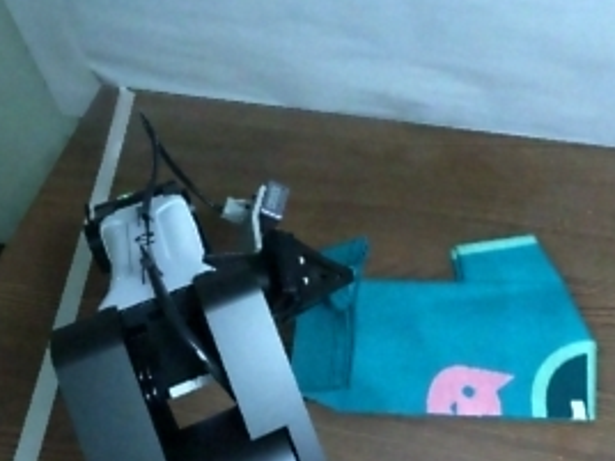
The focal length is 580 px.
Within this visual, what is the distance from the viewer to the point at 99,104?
924 millimetres

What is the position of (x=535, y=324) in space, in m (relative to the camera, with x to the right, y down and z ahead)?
(0.264, 0.109, 0.670)

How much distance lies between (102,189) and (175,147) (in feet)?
0.400

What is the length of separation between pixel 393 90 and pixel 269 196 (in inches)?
14.26

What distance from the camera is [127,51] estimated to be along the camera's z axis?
88.9cm

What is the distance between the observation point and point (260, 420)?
9.69 inches

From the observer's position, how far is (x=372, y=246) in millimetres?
751

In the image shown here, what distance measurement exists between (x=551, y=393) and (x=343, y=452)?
234 mm

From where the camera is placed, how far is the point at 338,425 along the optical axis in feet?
2.035

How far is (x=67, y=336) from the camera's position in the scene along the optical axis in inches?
9.58

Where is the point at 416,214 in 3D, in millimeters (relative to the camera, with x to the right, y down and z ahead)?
(146, -21, 778)

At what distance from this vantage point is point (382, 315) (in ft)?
2.240

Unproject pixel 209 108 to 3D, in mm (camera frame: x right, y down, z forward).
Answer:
(-153, -191, 909)

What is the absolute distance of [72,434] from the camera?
62.4 centimetres

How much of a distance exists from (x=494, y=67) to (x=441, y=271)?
0.941 ft

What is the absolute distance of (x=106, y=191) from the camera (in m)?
0.819
